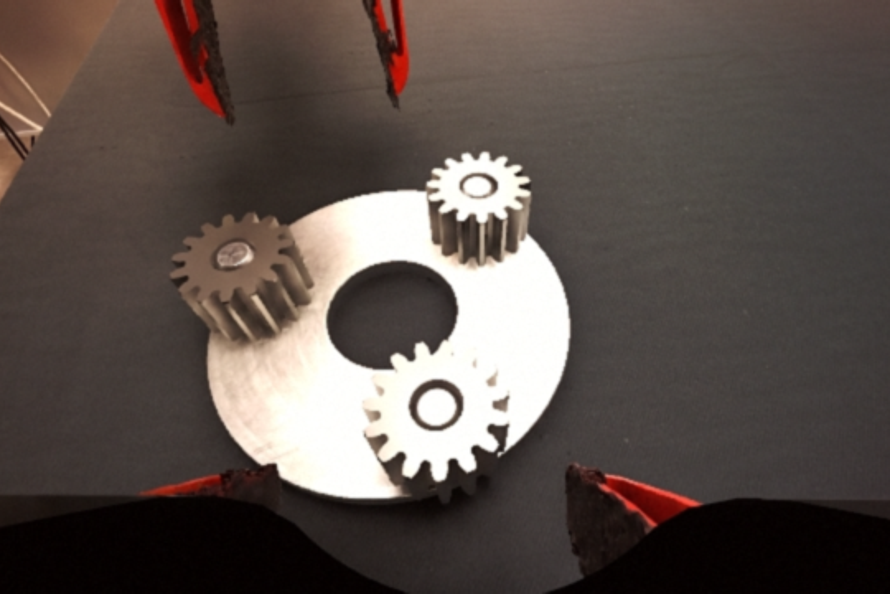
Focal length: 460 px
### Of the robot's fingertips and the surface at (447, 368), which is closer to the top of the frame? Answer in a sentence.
The surface at (447, 368) is nearer the top of the frame than the robot's fingertips.

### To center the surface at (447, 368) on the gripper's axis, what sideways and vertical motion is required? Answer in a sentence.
The sideways and vertical offset from the gripper's axis to the surface at (447, 368) is 0.2 centimeters right and 2.7 centimeters up.

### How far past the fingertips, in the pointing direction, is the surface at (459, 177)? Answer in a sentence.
To be level with the surface at (459, 177), the gripper must still advance 8.8 centimeters.

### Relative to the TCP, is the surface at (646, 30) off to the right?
Yes

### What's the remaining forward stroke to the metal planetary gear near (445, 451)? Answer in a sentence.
Only counting the approach direction, the metal planetary gear near (445, 451) is forward of the fingertip plane by 3.4 centimeters.

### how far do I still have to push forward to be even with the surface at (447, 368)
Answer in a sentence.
Depth-wise, along the approach, the surface at (447, 368) lies in front of the fingers by 4.6 centimeters.

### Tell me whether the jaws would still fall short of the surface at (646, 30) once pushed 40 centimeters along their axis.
No

